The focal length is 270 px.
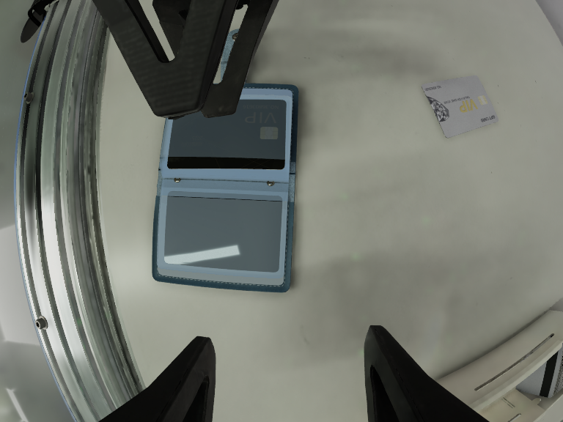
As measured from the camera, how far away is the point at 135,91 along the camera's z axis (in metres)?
0.197

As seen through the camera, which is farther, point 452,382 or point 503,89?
point 503,89

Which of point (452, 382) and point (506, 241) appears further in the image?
point (506, 241)

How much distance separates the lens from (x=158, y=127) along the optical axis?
195 mm

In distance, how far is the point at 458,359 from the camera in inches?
7.32

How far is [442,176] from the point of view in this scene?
0.641ft

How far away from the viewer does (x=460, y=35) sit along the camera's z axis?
0.677 feet

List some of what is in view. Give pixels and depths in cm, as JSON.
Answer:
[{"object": "dark card", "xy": [236, 165], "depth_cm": 18.0}, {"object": "grey gift card", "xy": [460, 97], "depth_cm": 19.9}, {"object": "blue card holder", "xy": [228, 242], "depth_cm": 18.4}]

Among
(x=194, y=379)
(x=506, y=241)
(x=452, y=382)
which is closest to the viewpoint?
(x=194, y=379)

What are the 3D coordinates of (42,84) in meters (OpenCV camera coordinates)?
(-0.259, -0.137, 0.184)

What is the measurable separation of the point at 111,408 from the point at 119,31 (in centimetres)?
29.6

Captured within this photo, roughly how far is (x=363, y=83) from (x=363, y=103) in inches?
0.80

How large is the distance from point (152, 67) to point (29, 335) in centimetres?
31.7

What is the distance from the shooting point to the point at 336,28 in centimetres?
20.3

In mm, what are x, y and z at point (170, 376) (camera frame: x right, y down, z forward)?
(-33, 48, 63)

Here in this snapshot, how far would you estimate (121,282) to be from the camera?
0.614 ft

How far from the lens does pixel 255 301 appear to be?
188 millimetres

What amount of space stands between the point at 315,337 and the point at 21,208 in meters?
0.304
